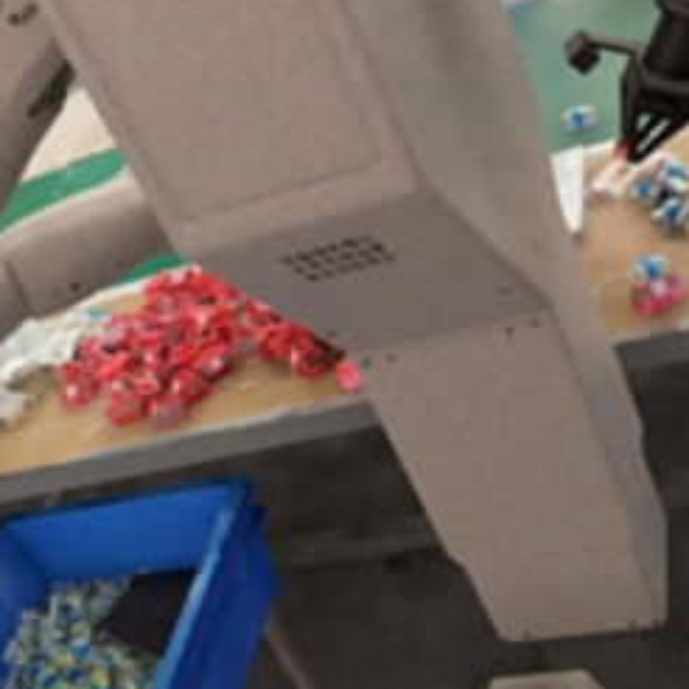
**Question:** Measure how far pixel (315, 525) and pixel (317, 452) are from each other. [m] Just the number.
**Answer:** 0.23

**Question:** Please report the distance between the lens and pixel (317, 452). [m] Just the number.
**Answer:** 2.73

**Question:** Taking pixel (679, 91) as the closer one, how much farther is pixel (303, 382), in m? Just the number.
**Answer:** 0.21

**Question:** Find the distance between pixel (483, 569) and the camera. [m] Just the number.
**Answer:** 1.27

**Question:** Kindly provide the distance between pixel (354, 676) and pixel (567, 544). [m] Just the number.
**Answer:** 1.02

**Question:** What's the distance to pixel (567, 544) from the camera position, in m? Just the number.
**Answer:** 1.23

**Question:** Distance of pixel (315, 525) from the lens, in m? Just the number.
**Answer:** 2.53

**Question:** Quick one: depth of pixel (354, 676), in m? Just the number.
**Answer:** 2.16

